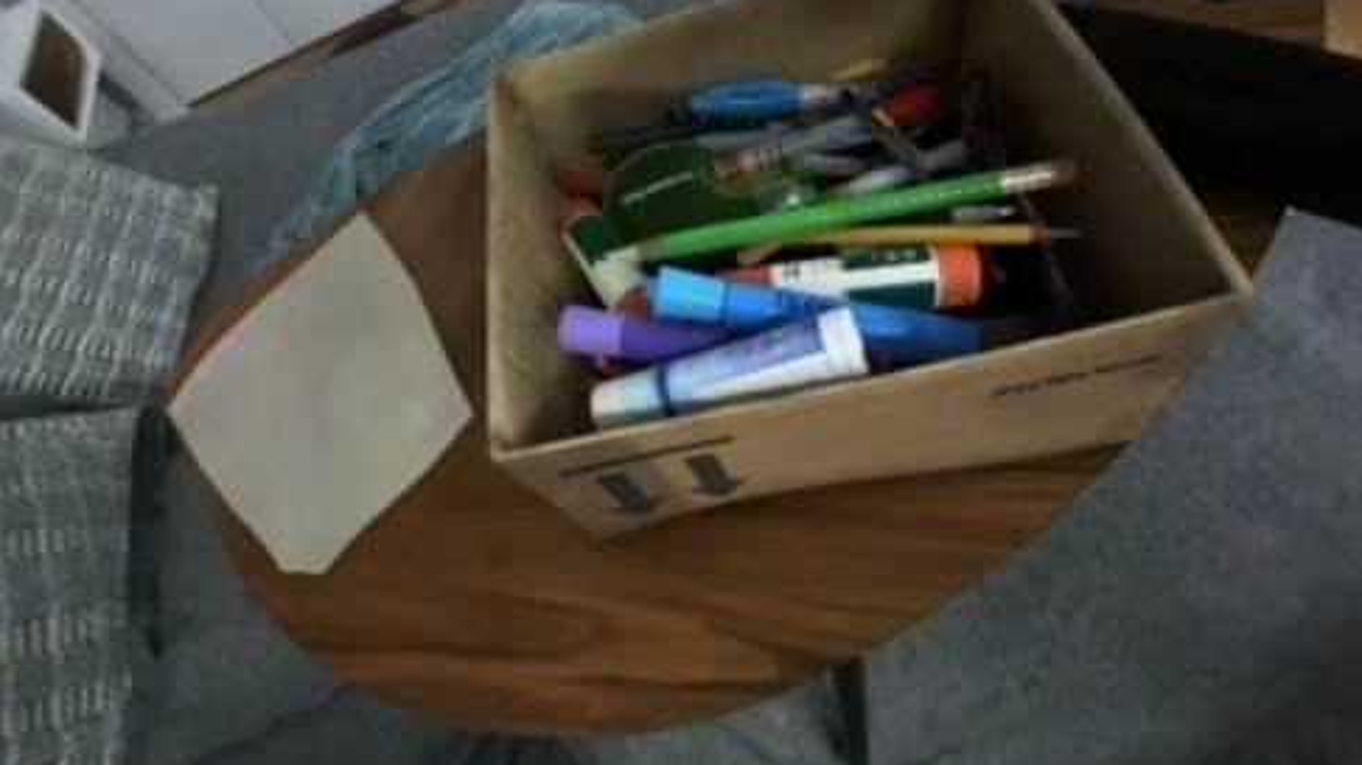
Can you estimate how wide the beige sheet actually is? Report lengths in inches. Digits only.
5.7

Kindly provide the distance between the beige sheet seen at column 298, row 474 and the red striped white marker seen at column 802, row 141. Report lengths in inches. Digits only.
12.1

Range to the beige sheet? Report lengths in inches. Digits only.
14.9

